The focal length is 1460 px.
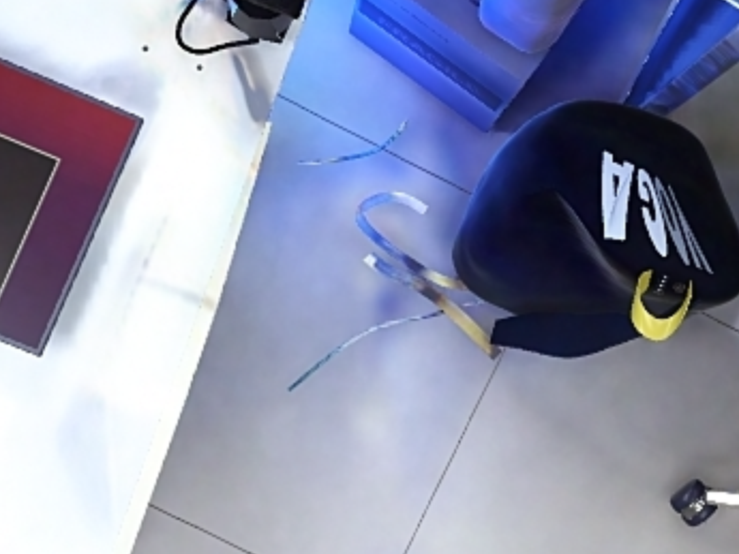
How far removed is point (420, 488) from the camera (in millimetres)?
2060

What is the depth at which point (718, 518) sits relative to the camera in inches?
82.12

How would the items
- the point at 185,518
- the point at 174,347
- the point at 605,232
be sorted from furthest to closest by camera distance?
1. the point at 185,518
2. the point at 605,232
3. the point at 174,347

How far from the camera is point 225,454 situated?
2046 millimetres

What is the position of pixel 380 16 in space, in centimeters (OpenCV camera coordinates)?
(1.5, -34.4, 193.8)

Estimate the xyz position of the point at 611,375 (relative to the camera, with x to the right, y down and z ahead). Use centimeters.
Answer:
(35.0, 14.2, 209.5)

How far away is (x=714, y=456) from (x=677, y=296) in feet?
1.535

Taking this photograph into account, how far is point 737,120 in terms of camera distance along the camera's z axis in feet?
7.034

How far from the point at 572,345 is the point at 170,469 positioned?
0.588 m

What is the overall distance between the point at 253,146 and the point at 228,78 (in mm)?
67

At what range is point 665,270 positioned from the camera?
1693 mm

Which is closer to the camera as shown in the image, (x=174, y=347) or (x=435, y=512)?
(x=174, y=347)

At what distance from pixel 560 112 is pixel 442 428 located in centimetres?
53.1

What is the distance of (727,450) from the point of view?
2096 mm

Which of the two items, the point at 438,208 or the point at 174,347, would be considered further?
the point at 438,208

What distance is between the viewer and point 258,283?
2.071 metres

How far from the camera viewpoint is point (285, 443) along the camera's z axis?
2053mm

